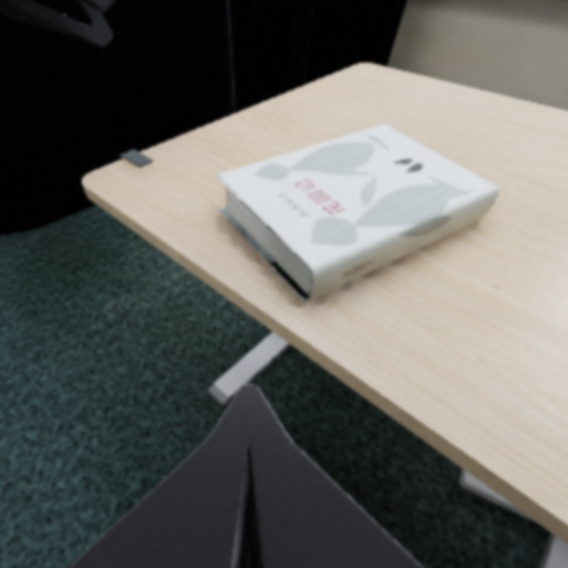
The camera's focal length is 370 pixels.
Query: How far does the TCP still need to travel forward to reach the level of the white hardcover book near (x=315, y=226), in meters? Digits only.
Result: 0.211
Query: What's the horizontal offset of the white hardcover book near (x=315, y=226) from the tool tip in this view, in meters?
Result: right by 0.051
Query: How far do I shift left or right to line up with the point at (x=563, y=306), in meters?
Result: right by 0.242
